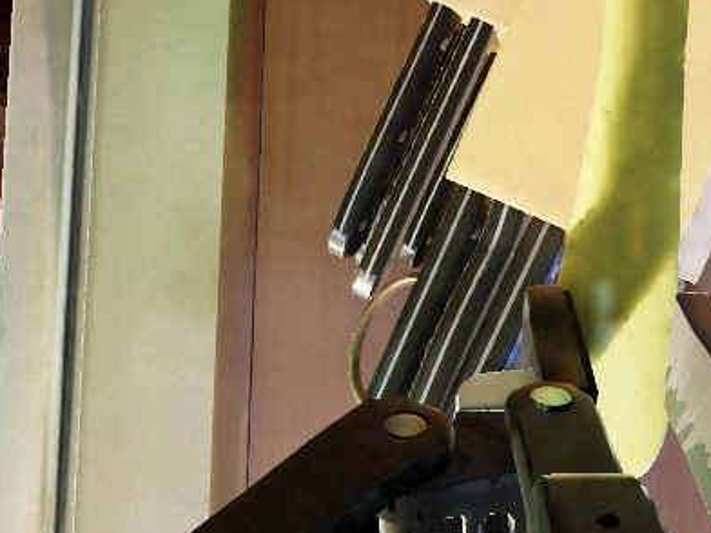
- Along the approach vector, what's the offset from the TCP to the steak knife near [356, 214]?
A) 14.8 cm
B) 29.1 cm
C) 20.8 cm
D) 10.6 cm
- C)
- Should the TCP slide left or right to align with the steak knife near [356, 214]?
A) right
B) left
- B)
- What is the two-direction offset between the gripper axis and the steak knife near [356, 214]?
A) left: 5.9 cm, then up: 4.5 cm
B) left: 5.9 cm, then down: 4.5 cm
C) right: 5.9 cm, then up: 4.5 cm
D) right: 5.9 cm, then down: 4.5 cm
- B)
